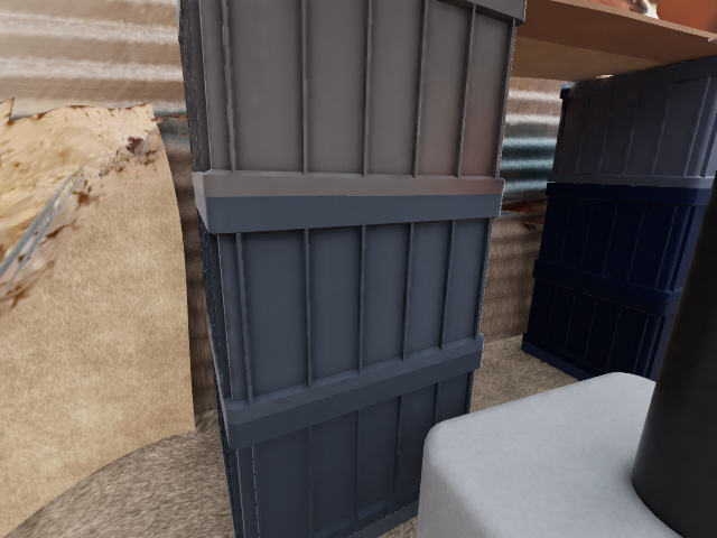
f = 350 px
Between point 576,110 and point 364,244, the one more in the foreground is point 364,244.
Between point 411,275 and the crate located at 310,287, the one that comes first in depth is the crate located at 310,287.
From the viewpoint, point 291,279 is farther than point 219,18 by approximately 100mm.
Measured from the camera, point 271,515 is 510mm away.
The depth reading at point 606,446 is 469mm.
